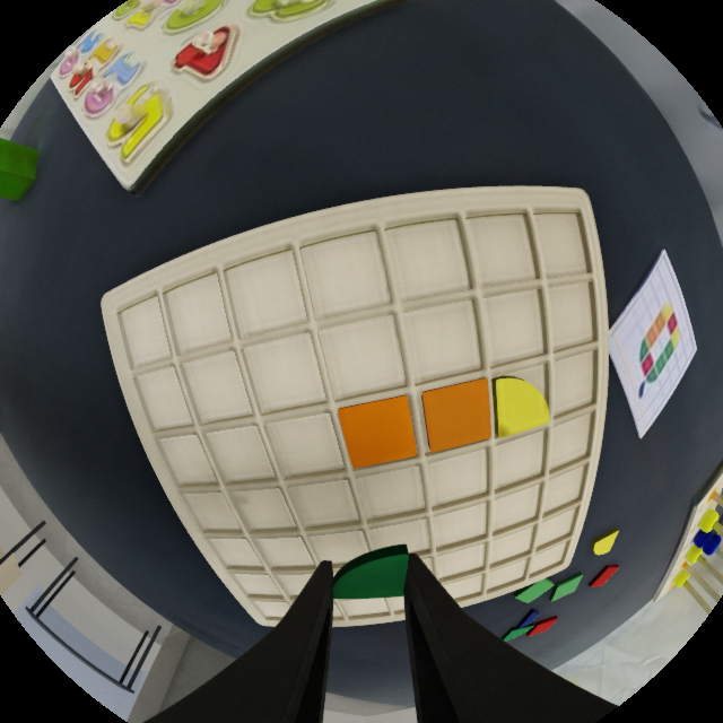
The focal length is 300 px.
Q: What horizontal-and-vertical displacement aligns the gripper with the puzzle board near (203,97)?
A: Move the gripper 2.7 inches to the left and 6.8 inches up.
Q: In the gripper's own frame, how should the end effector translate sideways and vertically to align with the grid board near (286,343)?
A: The in-plane displacement from the gripper axis to the grid board near (286,343) amounts to 1.1 inches to the left and 2.6 inches up.
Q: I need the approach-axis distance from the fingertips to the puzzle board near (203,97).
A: 1.4 inches forward.
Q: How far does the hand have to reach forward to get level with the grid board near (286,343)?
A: Looks like 1.5 inches.
